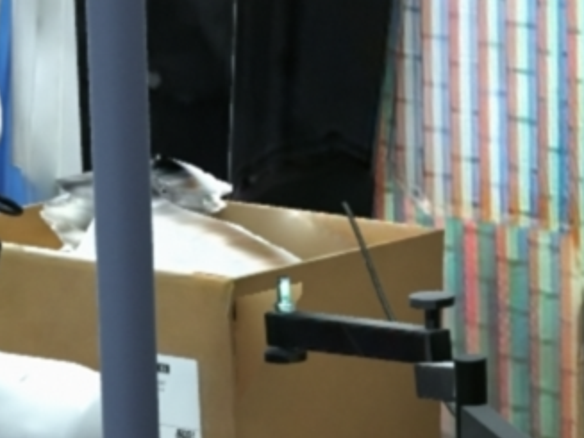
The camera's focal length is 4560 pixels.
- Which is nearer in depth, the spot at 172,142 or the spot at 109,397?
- I'd say the spot at 109,397.
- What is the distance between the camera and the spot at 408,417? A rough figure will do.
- 402 cm.
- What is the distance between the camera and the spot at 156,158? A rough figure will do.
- Its depth is about 409 cm.
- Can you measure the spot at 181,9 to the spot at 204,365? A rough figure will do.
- 62 cm or so.
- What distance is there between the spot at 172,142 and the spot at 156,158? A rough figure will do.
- About 34 cm apart.
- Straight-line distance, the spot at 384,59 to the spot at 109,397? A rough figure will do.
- I'd say 172 cm.
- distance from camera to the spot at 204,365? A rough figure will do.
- It's roughly 387 cm from the lens.
